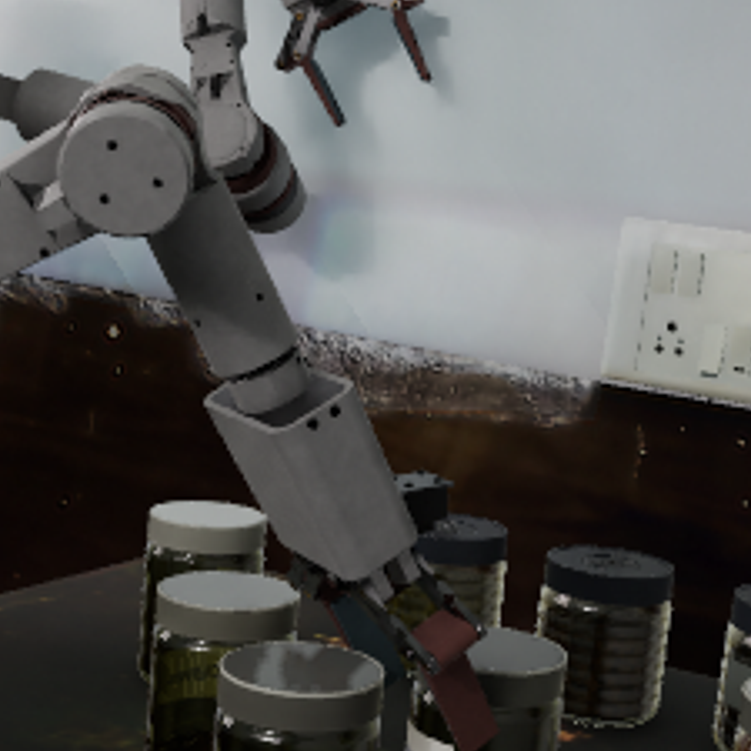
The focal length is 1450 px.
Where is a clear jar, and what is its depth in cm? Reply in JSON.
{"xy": [622, 672], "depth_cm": 96.5}
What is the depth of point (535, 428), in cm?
132.6
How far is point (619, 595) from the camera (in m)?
0.956
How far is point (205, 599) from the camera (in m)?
0.765
